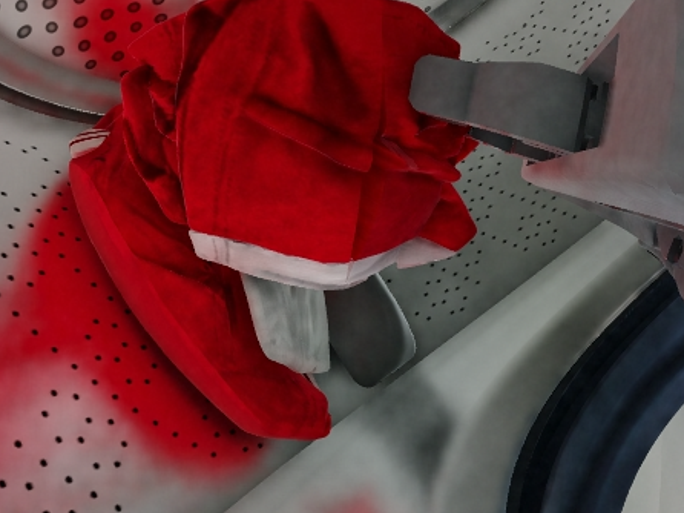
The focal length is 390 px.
From the viewpoint of this photo, the point at (445, 321) is twenty-nine centimetres away.
The distance from the camera to the point at (146, 441) is thirteen centimetres.
Between the point at (157, 372) and the point at (437, 341), the one that comes first in depth is the point at (157, 372).
